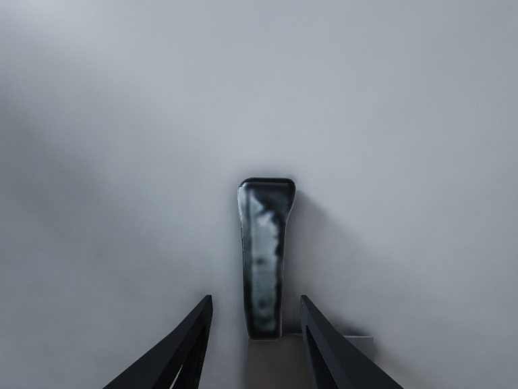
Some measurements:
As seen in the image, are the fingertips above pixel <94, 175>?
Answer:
no
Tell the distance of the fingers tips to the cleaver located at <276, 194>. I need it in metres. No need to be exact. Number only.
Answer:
0.07
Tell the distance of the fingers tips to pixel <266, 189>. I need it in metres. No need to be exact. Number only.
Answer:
0.07
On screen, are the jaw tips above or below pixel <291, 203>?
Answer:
below
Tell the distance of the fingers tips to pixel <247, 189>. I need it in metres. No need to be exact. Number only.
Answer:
0.07
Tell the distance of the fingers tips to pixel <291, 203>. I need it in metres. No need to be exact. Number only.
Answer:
0.07
